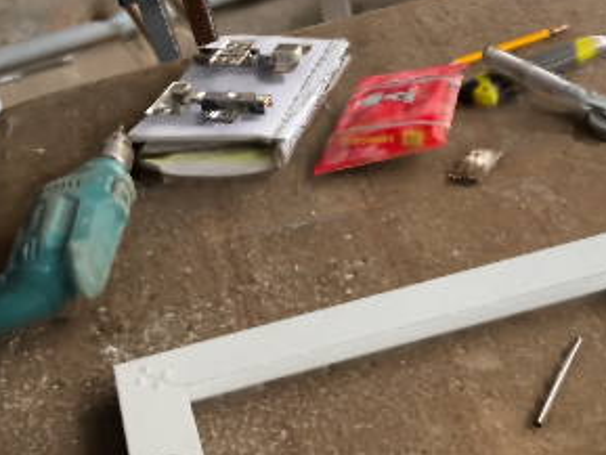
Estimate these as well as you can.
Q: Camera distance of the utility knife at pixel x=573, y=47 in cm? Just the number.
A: 123.8
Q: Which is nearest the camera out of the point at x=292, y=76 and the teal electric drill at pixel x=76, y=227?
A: teal electric drill at pixel x=76, y=227
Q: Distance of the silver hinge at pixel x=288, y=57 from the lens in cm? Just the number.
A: 126.9
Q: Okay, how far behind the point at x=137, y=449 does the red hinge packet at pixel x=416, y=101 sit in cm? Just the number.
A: 32.4
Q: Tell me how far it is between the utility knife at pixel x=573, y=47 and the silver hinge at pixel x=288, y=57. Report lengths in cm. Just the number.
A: 25.6
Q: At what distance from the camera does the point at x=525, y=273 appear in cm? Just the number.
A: 94.0
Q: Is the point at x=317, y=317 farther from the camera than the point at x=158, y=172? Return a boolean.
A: False
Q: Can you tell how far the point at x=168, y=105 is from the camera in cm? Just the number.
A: 122.0
